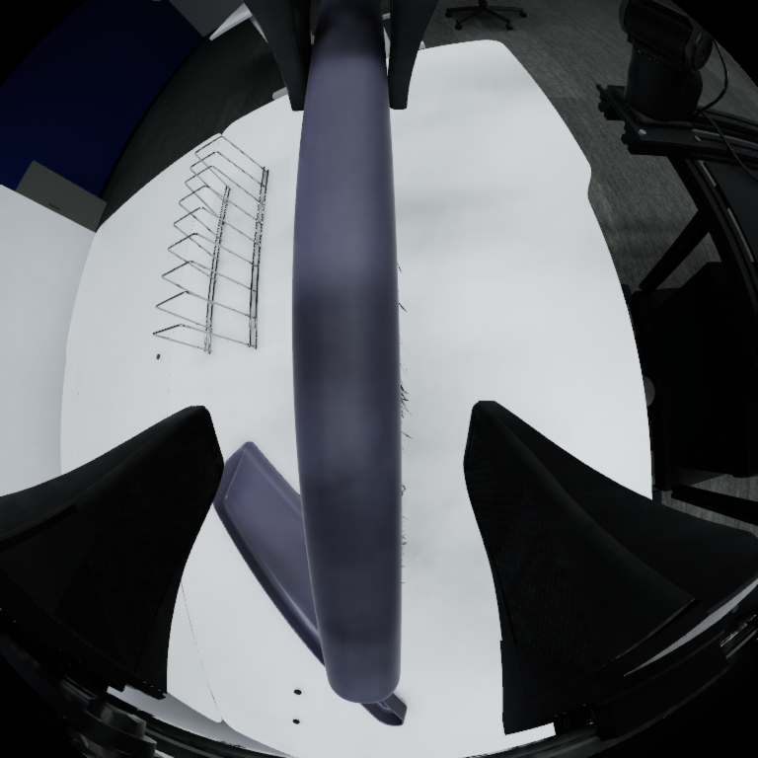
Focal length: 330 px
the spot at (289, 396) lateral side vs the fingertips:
Left
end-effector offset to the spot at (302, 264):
Left 0.8 centimeters / up 4.2 centimeters / forward 1.1 centimeters
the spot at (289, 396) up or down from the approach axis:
Down
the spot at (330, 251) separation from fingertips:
4.6 centimeters
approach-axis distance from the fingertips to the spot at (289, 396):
23.0 centimeters
